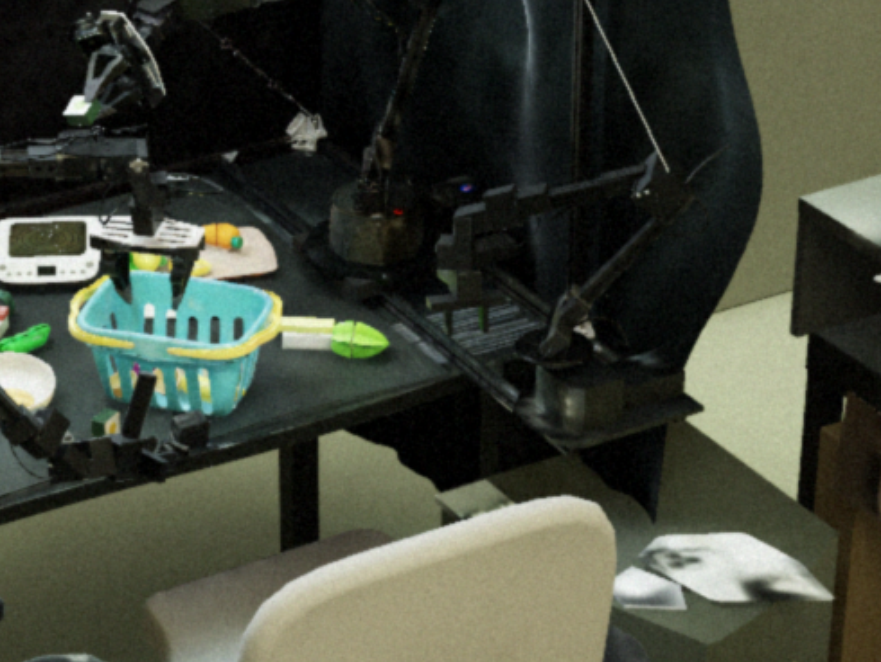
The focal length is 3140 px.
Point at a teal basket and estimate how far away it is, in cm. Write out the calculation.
Position in the image: (261, 319)
Endpoints: (68, 327), (258, 354)
Apparent size = √((258 − 68)² + (354 − 327)²) = 192 px
Real size ≈ 25.6 cm
Depth = focal length × real size ÷ apparent size = 3140 × 25.6 ÷ 192 = 418.7 cm
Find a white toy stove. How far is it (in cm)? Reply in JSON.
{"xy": [76, 263], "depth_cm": 452.8}
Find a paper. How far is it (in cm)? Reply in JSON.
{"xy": [669, 596], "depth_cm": 419.8}
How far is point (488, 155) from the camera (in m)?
4.597
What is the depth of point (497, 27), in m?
4.531
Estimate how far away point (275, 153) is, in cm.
489.8
